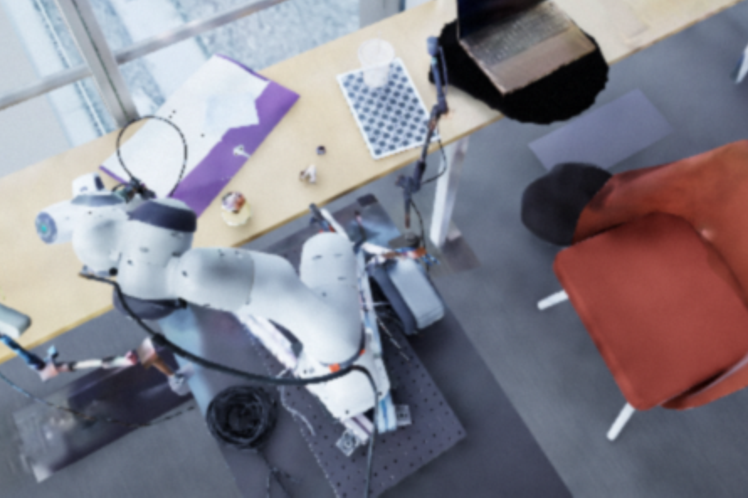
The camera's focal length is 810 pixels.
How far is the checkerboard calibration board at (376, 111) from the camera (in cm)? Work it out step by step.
Real size ~ 20.4 cm
Endpoints: (354, 122), (418, 92)
Apparent size = sqrt((418 - 354)**2 + (122 - 92)**2) = 71 px
Distance from the camera = focal length * real size / apparent size = 810 * 20.4 / 71 = 232.7 cm
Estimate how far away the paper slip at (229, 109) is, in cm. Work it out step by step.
Real size ~ 14.7 cm
Endpoints: (200, 114), (255, 105)
Apparent size = sqrt((255 - 200)**2 + (114 - 105)**2) = 56 px
Distance from the camera = focal length * real size / apparent size = 810 * 14.7 / 56 = 212.6 cm
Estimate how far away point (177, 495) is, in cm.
238.2
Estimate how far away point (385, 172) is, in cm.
217.4
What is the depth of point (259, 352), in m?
1.87
